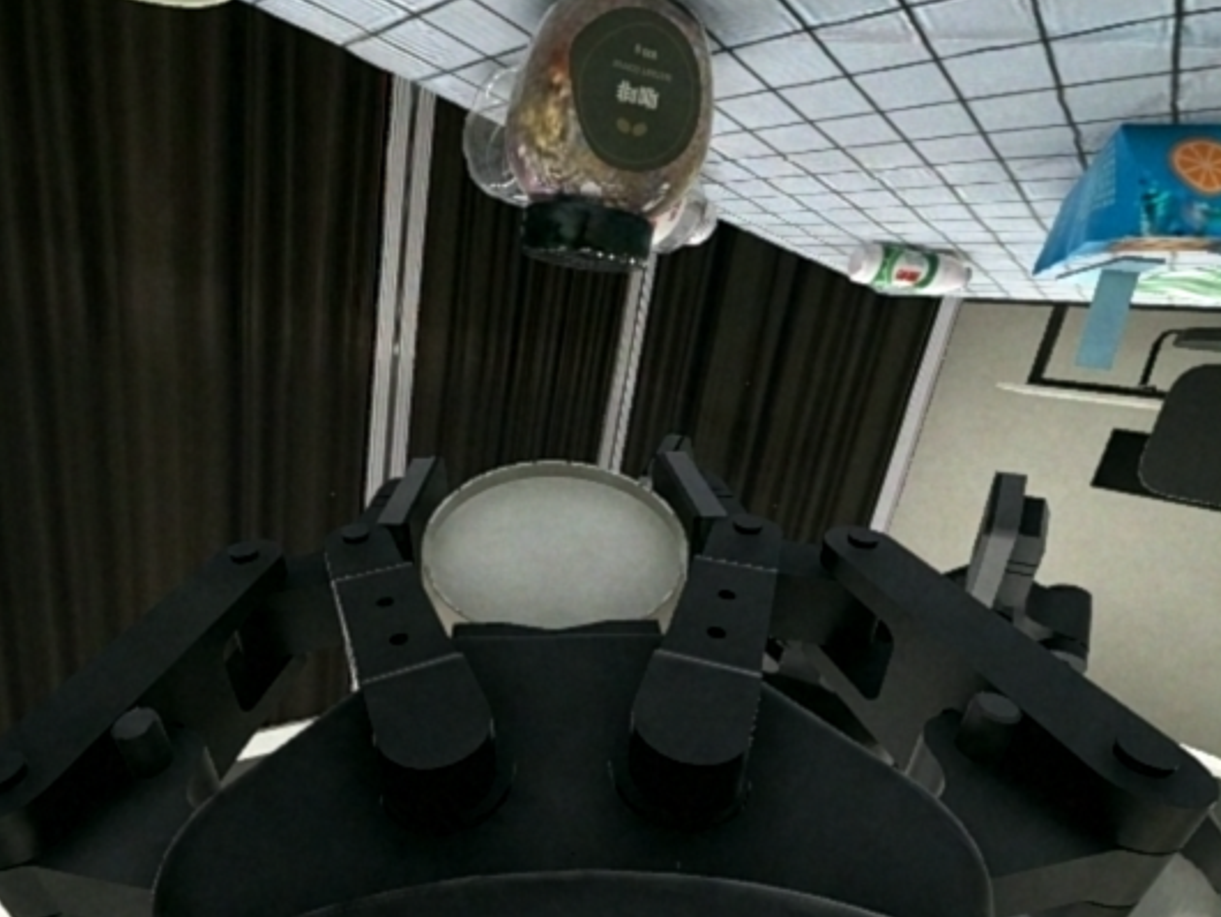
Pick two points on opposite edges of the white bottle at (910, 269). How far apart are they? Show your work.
Physical size: about 11.9 cm
Opposite edges: (850, 260), (969, 279)
Size in the image = sqrt((969 - 850)^2 + (279 - 260)^2) = 121 px
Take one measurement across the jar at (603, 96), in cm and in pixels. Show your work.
Physical size: about 8.7 cm
Opposite edges: (514, 82), (713, 114)
Size in the image = sqrt((713 - 514)^2 + (114 - 82)^2) = 202 px
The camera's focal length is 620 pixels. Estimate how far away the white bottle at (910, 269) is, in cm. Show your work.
Distance = focal length * physical size / size in the image = 620 * 11.9 / 121 = 61.0 cm
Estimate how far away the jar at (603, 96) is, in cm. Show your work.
Distance = focal length * physical size / size in the image = 620 * 8.7 / 202 = 26.7 cm
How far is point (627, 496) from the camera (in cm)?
13.8
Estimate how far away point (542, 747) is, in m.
0.07
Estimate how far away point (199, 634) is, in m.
0.09
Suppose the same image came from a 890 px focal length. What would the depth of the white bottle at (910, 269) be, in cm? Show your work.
Distance = focal length * physical size / size in the image = 890 * 11.9 / 121 = 87.5 cm
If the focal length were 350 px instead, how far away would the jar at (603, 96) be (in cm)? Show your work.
Distance = focal length * physical size / size in the image = 350 * 8.7 / 202 = 15.1 cm
